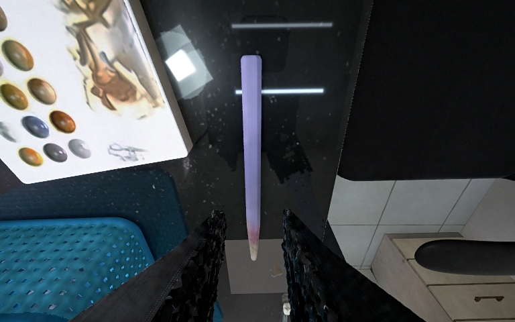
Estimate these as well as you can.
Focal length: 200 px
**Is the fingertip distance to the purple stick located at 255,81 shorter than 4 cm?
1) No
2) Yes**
1)

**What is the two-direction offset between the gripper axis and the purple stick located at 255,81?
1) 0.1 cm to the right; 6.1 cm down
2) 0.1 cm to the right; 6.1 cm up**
2)

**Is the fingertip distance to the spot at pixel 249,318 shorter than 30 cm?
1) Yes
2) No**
1)

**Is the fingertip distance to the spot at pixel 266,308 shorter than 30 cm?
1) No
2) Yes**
2)

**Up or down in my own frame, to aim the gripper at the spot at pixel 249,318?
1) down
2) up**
1)

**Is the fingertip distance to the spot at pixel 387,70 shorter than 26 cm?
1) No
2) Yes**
1)

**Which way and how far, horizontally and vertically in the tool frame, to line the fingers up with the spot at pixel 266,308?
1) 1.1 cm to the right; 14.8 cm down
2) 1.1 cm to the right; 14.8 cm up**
1)

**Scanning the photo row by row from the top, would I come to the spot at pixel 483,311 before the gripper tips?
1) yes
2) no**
2)

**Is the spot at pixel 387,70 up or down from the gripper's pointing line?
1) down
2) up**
2)

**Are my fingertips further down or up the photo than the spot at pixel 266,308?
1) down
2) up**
2)

